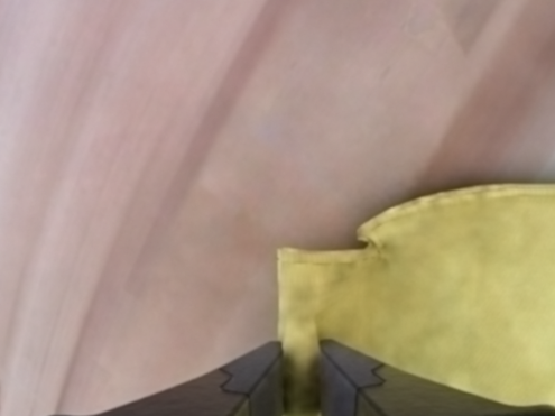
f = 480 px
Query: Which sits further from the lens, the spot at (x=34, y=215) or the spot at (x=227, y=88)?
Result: spot at (x=34, y=215)
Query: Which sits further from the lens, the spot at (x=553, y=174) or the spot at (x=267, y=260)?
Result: spot at (x=267, y=260)
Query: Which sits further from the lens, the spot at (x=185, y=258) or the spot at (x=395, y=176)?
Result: spot at (x=185, y=258)
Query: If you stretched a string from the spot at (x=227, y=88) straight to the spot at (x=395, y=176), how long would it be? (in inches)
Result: 2.5
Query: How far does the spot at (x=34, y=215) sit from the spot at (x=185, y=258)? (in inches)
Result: 3.0
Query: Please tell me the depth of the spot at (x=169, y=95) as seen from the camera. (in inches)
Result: 6.5
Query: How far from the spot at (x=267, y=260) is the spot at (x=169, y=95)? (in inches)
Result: 2.7
